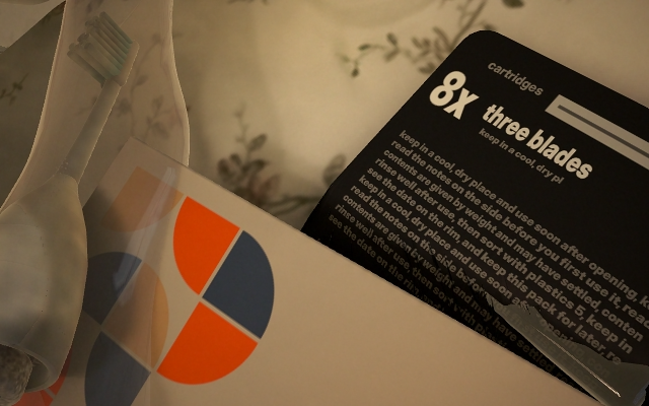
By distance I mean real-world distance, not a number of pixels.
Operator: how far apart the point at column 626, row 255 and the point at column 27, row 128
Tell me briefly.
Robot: Estimated: 24.4cm.
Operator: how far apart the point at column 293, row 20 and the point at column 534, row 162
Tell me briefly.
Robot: Estimated: 12.4cm.
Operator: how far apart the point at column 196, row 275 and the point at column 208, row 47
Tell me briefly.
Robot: Estimated: 12.8cm.
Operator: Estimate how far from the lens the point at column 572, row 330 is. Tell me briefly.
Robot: Depth: 12.6cm.
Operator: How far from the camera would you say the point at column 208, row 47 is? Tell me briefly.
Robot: 22.7cm.
